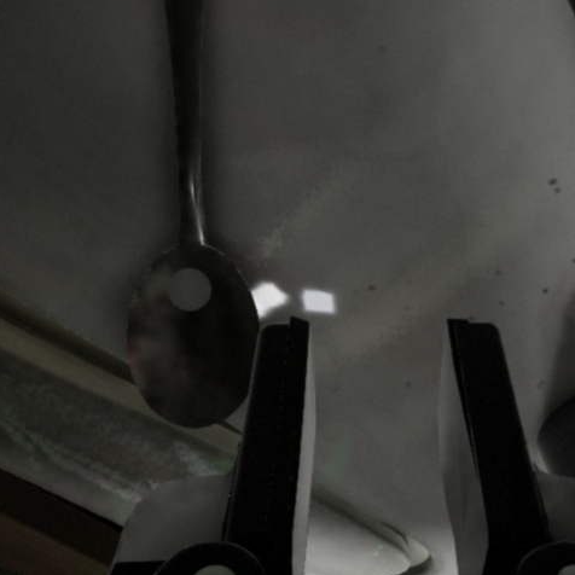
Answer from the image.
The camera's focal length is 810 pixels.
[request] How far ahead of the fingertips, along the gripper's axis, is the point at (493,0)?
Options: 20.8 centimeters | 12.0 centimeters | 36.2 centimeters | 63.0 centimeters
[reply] 12.0 centimeters
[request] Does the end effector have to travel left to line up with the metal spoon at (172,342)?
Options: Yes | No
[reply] Yes
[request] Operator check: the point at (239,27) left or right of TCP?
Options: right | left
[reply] left
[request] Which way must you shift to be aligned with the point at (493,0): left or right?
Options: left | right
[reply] right
